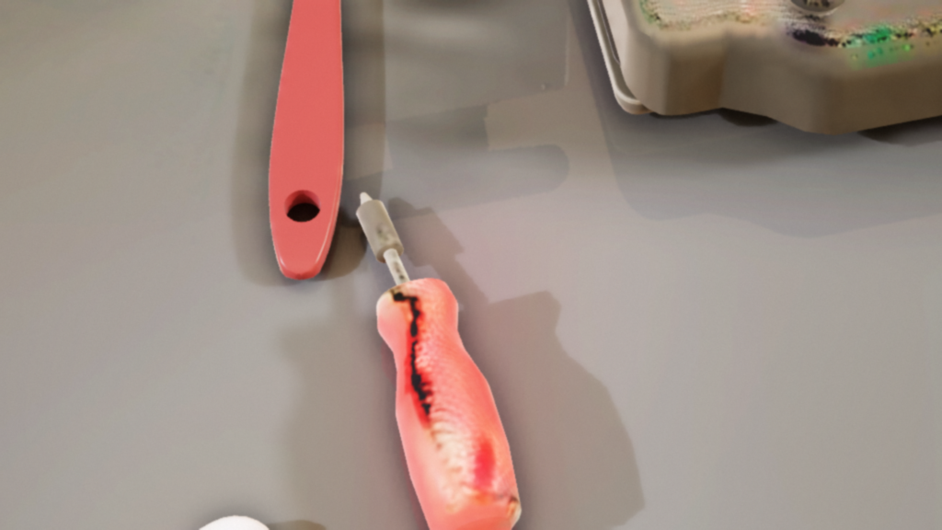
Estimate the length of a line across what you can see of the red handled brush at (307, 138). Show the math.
True size ≈ 1.8 cm
Opposite edges: (272, 137), (343, 141)
Size in pixels = √((343 - 272)² + (141 - 137)²) = 71 px
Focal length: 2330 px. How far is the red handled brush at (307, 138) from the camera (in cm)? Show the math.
Depth = focal length × true size / size in pixels = 2330 × 1.8 / 71 = 59.1 cm
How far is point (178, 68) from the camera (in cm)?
60.7
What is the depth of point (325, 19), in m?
0.604
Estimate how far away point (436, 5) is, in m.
0.616
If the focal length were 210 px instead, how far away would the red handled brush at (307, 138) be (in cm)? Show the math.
Depth = focal length × true size / size in pixels = 210 × 1.8 / 71 = 5.3 cm
